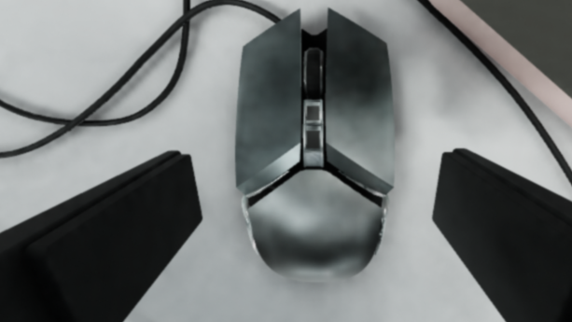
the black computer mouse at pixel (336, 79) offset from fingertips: 0.3 inches right, 1.2 inches up, 1.2 inches forward
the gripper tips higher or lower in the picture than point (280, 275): higher
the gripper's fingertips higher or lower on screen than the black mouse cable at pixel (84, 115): lower
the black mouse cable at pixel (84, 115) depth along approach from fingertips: 1.9 inches
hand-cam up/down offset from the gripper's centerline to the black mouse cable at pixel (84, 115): 0.5 inches up
